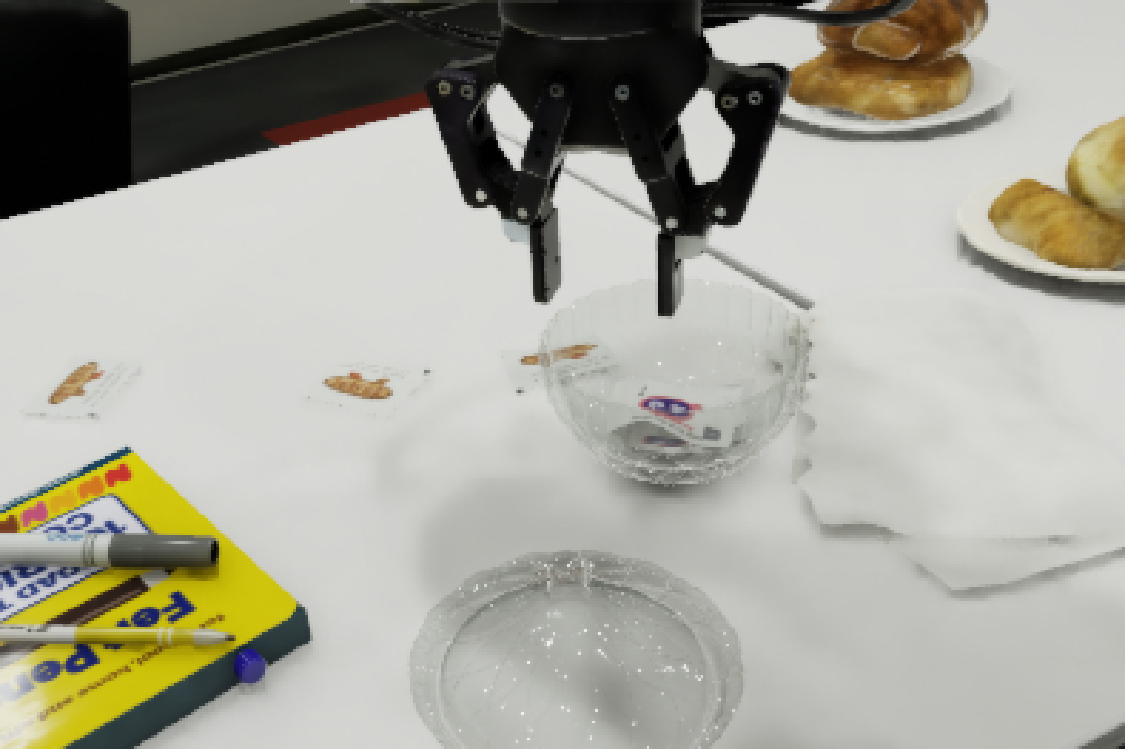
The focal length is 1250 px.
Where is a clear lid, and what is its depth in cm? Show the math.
Position in the image: (622, 656)
Edges: (410, 673), (743, 673)
Apparent span = 743 − 410 = 333 px
Real span ≈ 12.4 cm
Depth = focal length × real span ÷ apparent span = 1250 × 12.4 ÷ 333 = 46.5 cm
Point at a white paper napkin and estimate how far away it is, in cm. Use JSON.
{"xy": [958, 440], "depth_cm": 57.8}
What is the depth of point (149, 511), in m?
0.579
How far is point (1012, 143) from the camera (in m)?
0.877
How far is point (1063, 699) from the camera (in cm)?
44.6
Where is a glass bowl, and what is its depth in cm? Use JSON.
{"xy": [759, 326], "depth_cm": 61.8}
